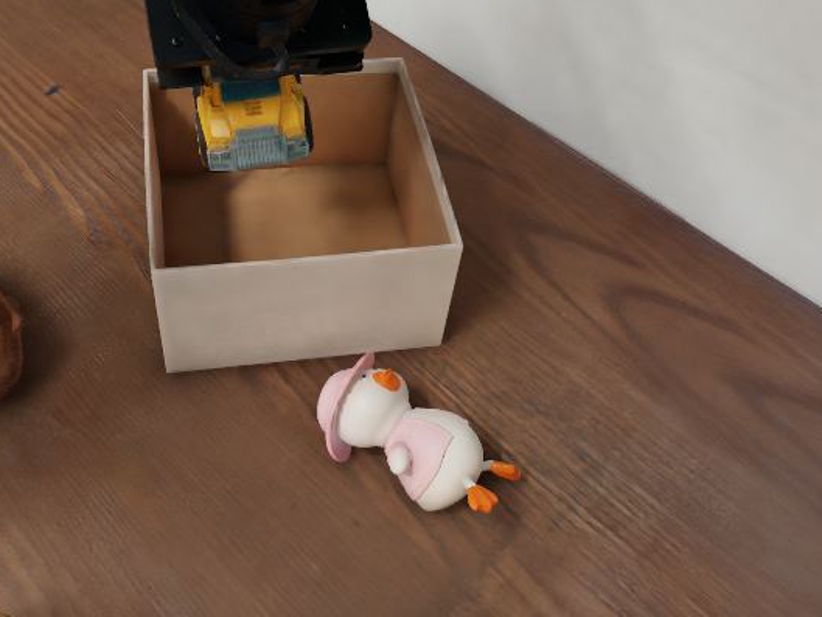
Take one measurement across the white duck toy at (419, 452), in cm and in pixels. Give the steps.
True size ≈ 12.1 cm
Endpoints: (323, 385), (492, 504)
Size in pixels = √((492 − 323)² + (504 − 385)²) = 207 px
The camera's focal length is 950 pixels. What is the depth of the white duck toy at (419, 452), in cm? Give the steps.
Distance = focal length × true size ÷ size in pixels = 950 × 12.1 ÷ 207 = 55.5 cm
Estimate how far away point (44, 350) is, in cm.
61.3
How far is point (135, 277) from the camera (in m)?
0.66
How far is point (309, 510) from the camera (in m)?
0.56
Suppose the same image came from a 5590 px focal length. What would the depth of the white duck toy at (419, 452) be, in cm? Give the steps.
Distance = focal length × true size ÷ size in pixels = 5590 × 12.1 ÷ 207 = 326.8 cm
